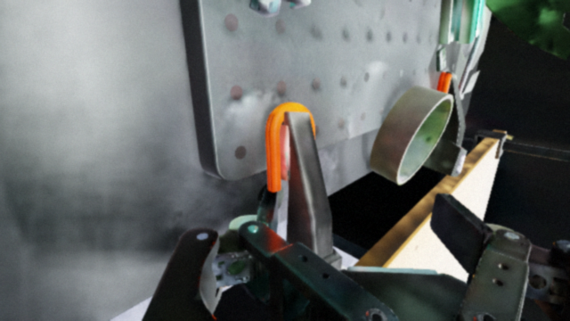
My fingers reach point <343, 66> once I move 6mm to the left, 74mm up and 16mm forward.
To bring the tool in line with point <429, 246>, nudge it right.
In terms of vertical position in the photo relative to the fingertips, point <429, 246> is further down.
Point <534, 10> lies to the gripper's right.
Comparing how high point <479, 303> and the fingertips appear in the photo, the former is lower.
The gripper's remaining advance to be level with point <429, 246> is 199mm.
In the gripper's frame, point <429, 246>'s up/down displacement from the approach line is 175mm down.
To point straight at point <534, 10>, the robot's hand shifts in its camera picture up.
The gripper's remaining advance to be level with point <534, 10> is 164mm.
